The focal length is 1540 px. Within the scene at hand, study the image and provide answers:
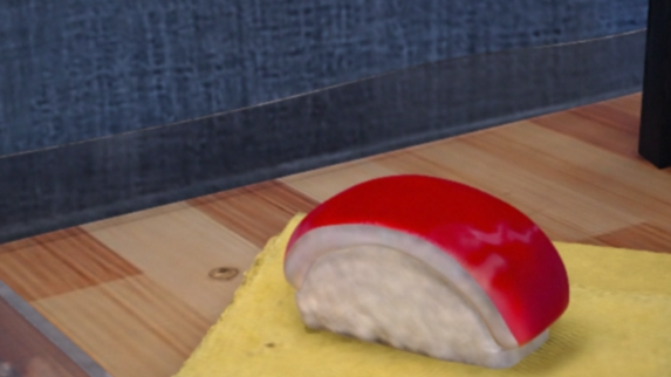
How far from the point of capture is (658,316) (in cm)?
32.8

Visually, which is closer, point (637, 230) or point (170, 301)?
point (170, 301)

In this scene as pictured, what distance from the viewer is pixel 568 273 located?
35.7cm

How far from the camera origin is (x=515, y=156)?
1.505 ft

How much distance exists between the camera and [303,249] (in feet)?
1.060

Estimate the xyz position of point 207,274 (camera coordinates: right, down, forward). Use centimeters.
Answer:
(-3.2, 2.1, 38.1)

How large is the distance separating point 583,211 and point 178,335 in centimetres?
12.4

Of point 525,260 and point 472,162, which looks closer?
point 525,260

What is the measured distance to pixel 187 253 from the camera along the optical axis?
395mm

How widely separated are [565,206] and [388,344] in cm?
11.3

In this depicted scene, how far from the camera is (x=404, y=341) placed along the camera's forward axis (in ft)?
1.040

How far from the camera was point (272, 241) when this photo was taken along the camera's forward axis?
39.1 cm

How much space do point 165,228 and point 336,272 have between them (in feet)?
0.335

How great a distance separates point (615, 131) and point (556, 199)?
0.211ft

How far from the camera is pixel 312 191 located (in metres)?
0.436

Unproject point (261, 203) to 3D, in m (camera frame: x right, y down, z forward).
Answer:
(-0.021, 0.004, 0.428)

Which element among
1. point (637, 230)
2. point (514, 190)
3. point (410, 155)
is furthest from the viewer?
point (410, 155)
